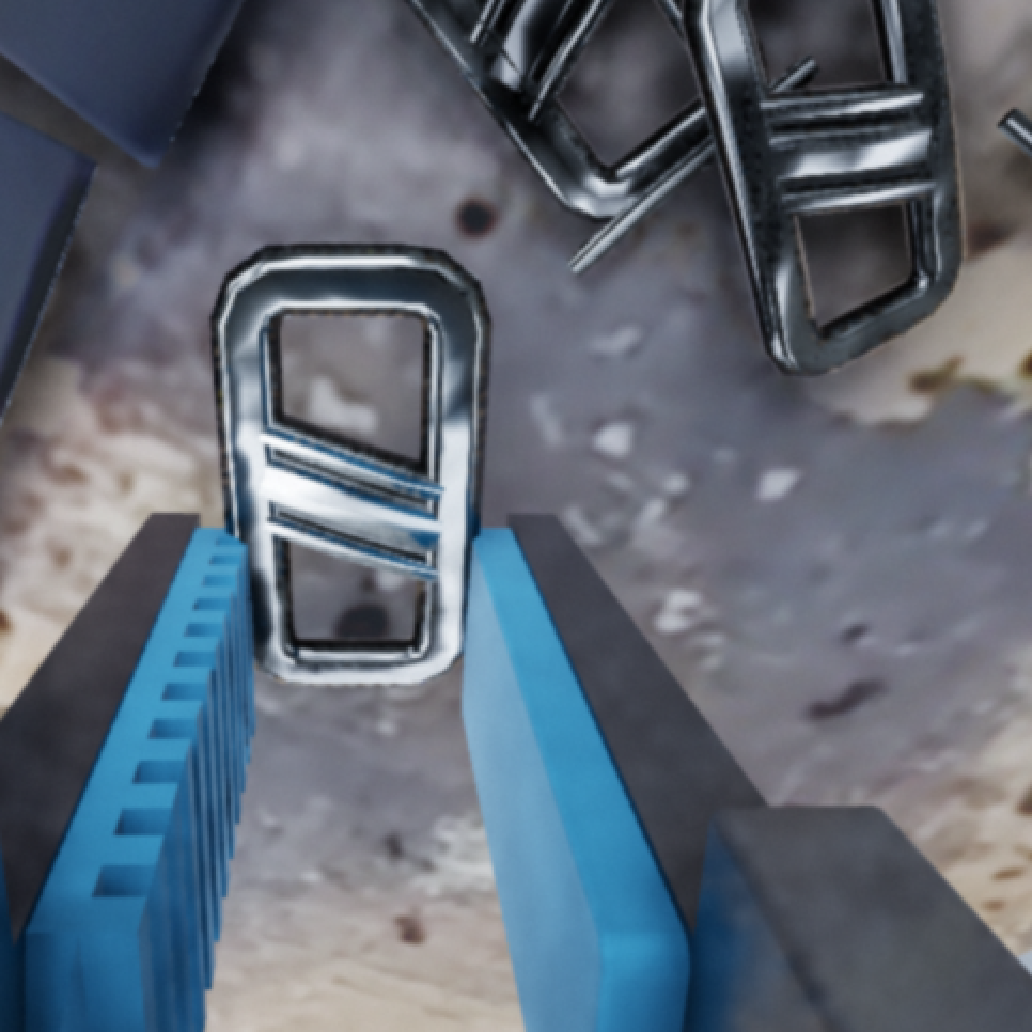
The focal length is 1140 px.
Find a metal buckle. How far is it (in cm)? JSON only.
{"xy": [424, 505], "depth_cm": 7.9}
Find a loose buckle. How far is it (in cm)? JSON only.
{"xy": [810, 157], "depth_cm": 8.3}
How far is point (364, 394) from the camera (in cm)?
10.2
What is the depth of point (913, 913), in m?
0.032
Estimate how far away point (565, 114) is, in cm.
8.5
